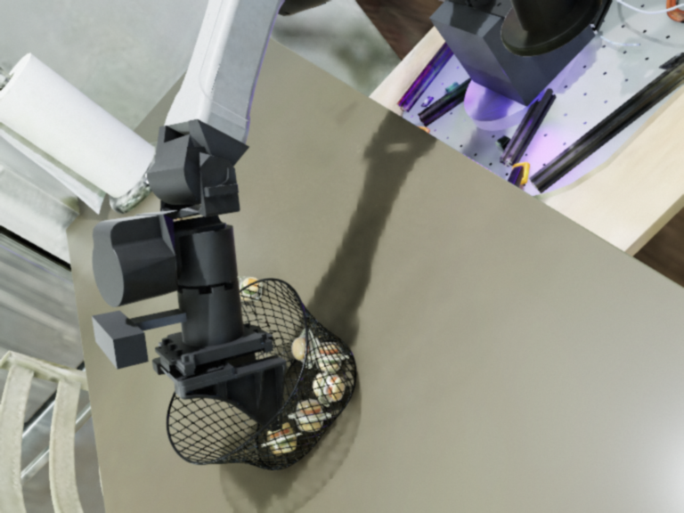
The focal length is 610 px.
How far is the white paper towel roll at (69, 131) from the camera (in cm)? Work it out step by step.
Physical size ≈ 16.7 cm
Endpoints: (42, 167), (93, 101)
Size in the image = √((93 − 42)² + (167 − 101)²) = 83 px
Depth = focal length × physical size ÷ size in the image = 610 × 16.7 ÷ 83 = 122.7 cm
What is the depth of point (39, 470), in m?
1.693
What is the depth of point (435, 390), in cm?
57.7
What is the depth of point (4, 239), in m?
1.385
